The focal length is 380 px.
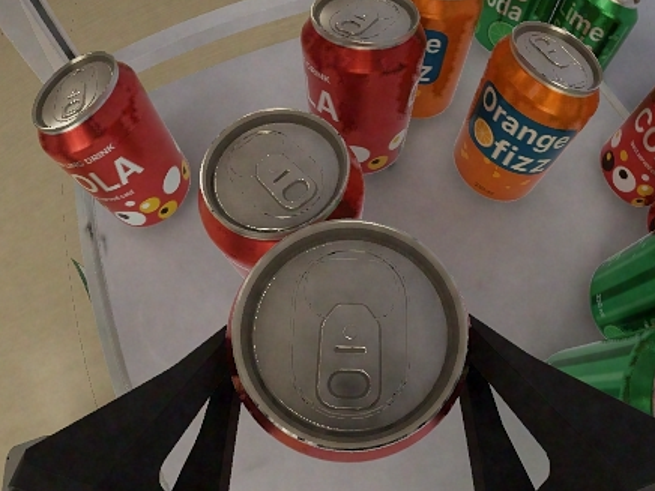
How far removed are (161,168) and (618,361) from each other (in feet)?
0.841

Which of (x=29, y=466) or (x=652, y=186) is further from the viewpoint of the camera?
(x=652, y=186)

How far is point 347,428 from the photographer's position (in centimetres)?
7.9

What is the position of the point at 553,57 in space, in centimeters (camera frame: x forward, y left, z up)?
(15.6, -11.4, 9.6)

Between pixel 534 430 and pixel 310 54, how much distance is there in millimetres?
177

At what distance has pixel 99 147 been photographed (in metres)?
0.164

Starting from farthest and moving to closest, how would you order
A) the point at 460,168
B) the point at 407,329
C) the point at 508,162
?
the point at 460,168 → the point at 508,162 → the point at 407,329

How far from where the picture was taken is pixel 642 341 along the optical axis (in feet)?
0.384

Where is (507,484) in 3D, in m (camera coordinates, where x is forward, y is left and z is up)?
(0.078, -0.046, -0.062)

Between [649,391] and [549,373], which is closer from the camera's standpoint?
[549,373]

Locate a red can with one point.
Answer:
(353, 388)

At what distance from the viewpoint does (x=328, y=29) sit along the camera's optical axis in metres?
0.164

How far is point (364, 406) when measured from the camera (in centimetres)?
7.9

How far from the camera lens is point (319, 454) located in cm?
8.3

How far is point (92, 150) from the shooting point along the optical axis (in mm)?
162

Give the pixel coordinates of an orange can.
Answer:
(517, 95)

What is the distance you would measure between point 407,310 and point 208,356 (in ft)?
0.161

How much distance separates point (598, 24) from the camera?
0.207 metres

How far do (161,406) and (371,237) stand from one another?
0.205 ft
